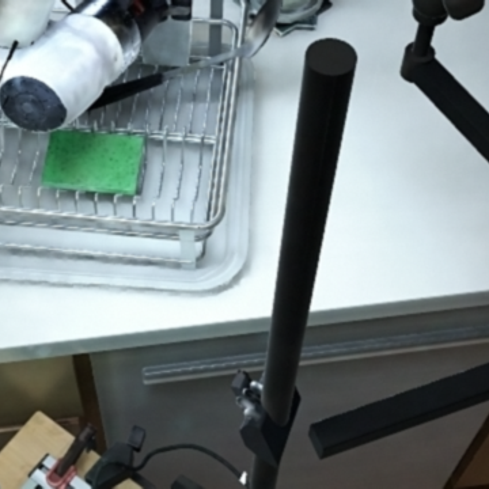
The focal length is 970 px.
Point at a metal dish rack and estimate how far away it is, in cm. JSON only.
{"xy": [185, 242], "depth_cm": 110.6}
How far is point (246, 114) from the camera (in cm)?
128.6
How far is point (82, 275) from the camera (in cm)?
116.9
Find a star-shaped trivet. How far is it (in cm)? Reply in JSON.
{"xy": [310, 23], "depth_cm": 139.8}
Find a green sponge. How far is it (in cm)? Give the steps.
Pixel: (74, 160)
Edges: (45, 157), (139, 166)
Apparent size = sqrt((139 - 45)^2 + (166 - 157)^2) = 94 px
True size ≈ 11.8 cm
Distance = focal length * true size / apparent size = 970 * 11.8 / 94 = 121.8 cm
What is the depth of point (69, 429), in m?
1.37
